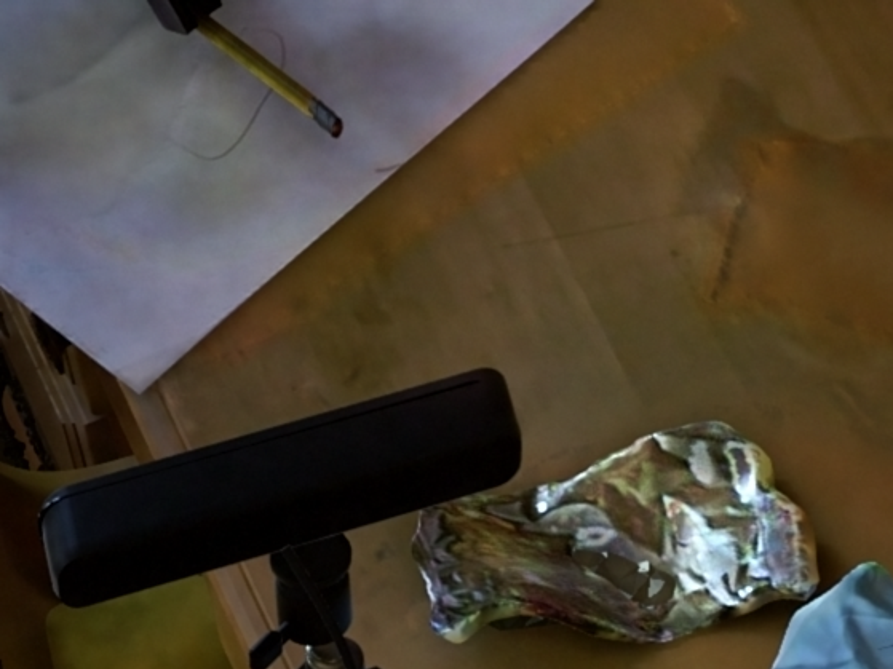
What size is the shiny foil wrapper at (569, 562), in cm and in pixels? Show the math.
Real span ≈ 15.3 cm
Edge pixels: (431, 604), (789, 498)
Span in the image = √((789 − 431)² + (604 − 498)²) = 373 px
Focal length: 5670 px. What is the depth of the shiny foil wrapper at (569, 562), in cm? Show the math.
Depth = focal length × real span ÷ span in the image = 5670 × 15.3 ÷ 373 = 232.6 cm
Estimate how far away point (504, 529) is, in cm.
232.1
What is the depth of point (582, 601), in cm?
229.6
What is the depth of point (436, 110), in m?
2.452
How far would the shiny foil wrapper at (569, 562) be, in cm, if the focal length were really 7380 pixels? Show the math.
Depth = focal length × real span ÷ span in the image = 7380 × 15.3 ÷ 373 = 302.7 cm
